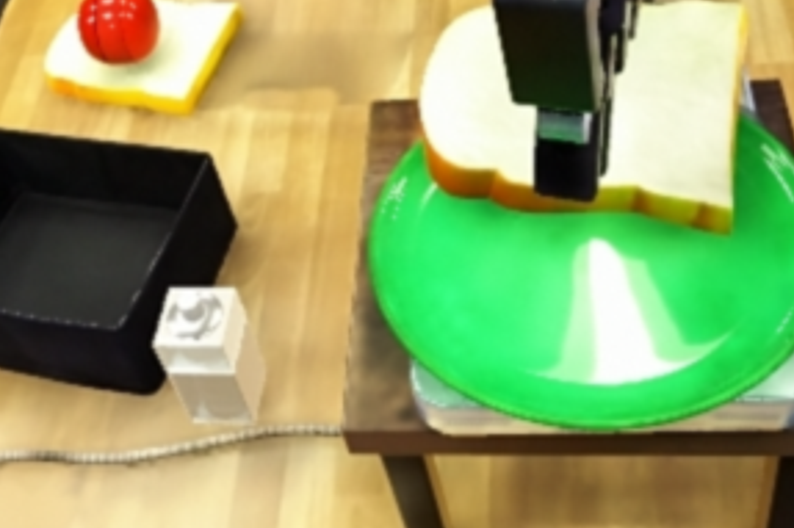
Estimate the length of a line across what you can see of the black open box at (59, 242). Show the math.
Real size ≈ 15.0 cm
Endpoints: (32, 375), (82, 138)
Size in the image = sqrt((82 - 32)^2 + (375 - 138)^2) = 242 px
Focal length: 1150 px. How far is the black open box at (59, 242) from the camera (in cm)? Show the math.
Depth = focal length * real size / size in the image = 1150 * 15.0 / 242 = 71.3 cm
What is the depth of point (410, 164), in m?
0.50
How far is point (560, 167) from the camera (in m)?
0.40
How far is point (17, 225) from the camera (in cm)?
76.3
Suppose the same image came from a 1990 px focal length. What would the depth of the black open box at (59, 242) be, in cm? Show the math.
Depth = focal length * real size / size in the image = 1990 * 15.0 / 242 = 123.3 cm
